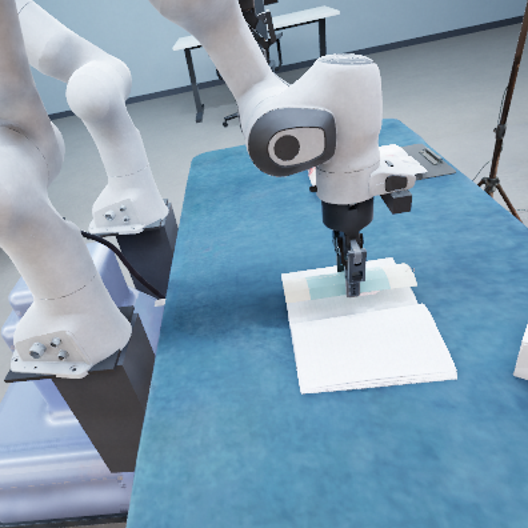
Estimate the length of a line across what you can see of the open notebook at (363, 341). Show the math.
Real size ≈ 21.1 cm
Edge pixels: (294, 351), (438, 331)
Apparent size = sqrt((438 - 294)^2 + (351 - 331)^2) = 145 px
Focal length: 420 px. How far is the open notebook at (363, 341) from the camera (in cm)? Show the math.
Distance from the camera = focal length * real size / apparent size = 420 * 21.1 / 145 = 61.1 cm
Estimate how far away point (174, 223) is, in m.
1.231
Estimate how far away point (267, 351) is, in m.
0.683
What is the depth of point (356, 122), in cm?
52.1
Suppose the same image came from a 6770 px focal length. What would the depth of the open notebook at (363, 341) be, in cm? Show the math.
Distance from the camera = focal length * real size / apparent size = 6770 * 21.1 / 145 = 985.2 cm
